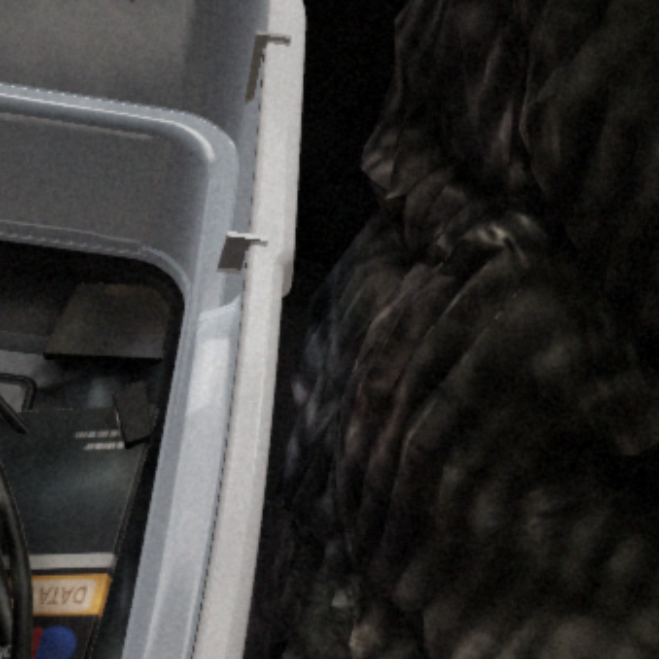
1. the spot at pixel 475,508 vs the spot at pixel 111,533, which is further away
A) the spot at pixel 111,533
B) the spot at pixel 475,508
A)
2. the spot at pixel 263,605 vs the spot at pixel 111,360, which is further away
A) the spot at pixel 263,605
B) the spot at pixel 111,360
B)
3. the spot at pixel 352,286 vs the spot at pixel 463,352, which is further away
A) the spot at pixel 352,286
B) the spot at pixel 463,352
A)
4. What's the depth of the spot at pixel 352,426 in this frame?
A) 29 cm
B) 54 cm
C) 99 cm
A)
